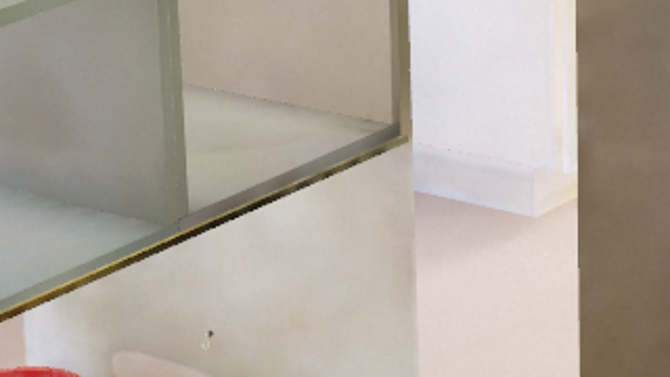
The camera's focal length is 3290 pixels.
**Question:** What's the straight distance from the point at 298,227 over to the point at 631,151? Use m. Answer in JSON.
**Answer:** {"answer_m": 1.25}

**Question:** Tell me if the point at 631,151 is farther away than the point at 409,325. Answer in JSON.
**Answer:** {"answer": true}

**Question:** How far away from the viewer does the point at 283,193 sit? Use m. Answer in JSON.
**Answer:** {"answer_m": 3.28}

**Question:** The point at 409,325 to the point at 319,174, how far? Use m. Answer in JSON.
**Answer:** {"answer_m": 0.26}

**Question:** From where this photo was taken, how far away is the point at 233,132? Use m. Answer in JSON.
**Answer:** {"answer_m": 3.43}

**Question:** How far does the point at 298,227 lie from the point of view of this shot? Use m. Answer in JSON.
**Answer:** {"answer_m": 3.57}

